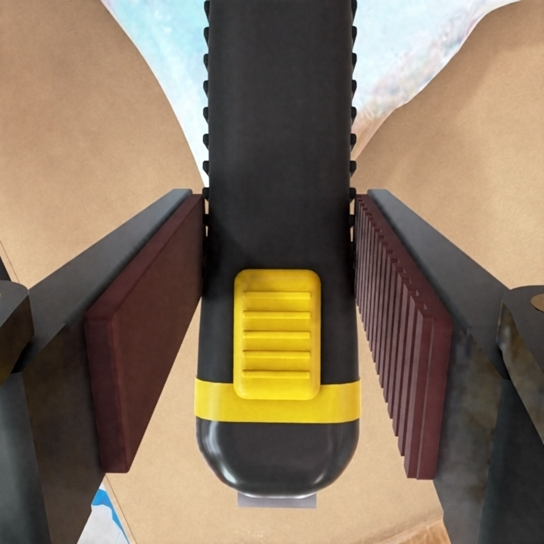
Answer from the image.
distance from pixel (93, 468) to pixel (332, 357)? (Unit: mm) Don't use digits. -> sixty-one millimetres
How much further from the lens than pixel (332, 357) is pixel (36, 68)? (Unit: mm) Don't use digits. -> one hundred fifty-nine millimetres
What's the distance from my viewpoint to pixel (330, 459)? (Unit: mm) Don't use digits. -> one hundred sixteen millimetres
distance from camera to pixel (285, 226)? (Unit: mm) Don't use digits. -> one hundred fifteen millimetres
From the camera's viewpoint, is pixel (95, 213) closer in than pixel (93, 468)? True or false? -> false
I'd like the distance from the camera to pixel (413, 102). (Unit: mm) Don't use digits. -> two hundred sixty-nine millimetres
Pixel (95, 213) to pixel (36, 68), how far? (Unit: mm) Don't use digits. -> seventy-nine millimetres
